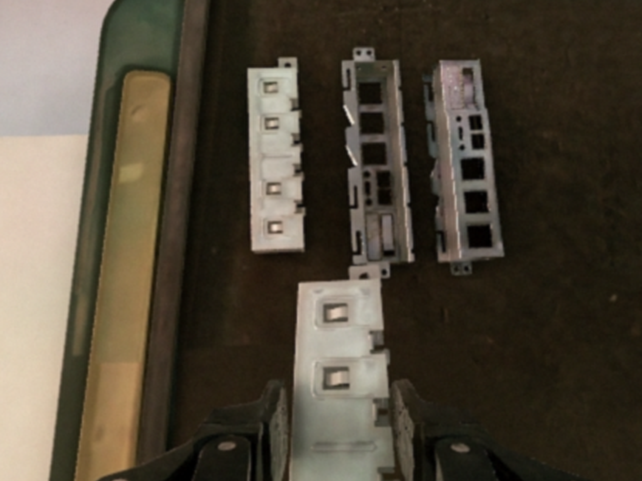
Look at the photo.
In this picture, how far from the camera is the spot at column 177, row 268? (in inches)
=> 10.2 in.
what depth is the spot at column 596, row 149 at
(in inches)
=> 11.2 in.
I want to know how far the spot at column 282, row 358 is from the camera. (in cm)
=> 25.7 cm.
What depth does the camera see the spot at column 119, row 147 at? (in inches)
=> 10.4 in.
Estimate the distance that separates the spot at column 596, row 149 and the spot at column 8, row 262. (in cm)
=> 40.4 cm.
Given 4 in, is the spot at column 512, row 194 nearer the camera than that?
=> No.
